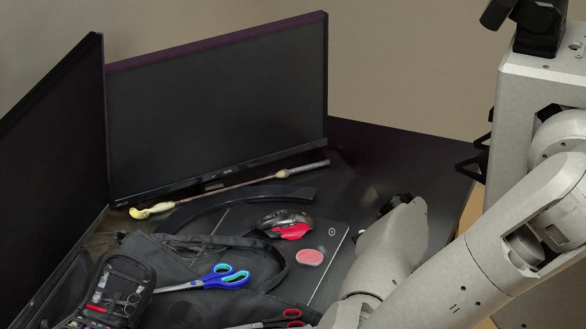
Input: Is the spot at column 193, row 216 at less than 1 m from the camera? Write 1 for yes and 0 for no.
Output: 0
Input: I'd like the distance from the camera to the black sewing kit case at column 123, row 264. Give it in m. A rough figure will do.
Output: approx. 2.4 m
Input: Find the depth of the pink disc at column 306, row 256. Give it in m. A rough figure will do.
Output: approx. 2.6 m
